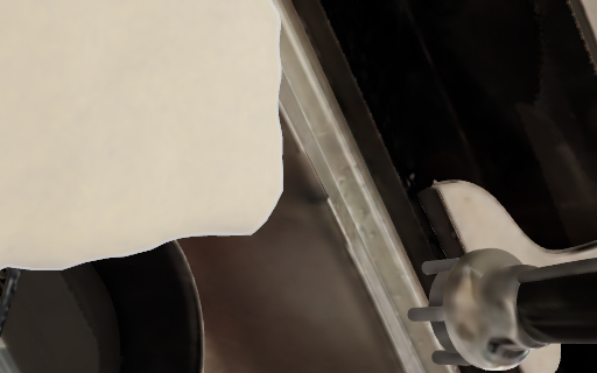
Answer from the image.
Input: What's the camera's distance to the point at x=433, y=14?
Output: 499 millimetres
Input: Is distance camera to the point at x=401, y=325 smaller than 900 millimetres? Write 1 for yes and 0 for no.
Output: 1
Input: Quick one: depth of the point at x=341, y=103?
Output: 478 millimetres
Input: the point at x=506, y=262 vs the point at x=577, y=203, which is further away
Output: the point at x=577, y=203
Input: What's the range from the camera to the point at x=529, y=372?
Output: 510 millimetres
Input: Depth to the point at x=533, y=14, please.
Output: 460 millimetres
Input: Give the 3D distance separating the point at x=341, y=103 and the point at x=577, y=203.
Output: 158 millimetres
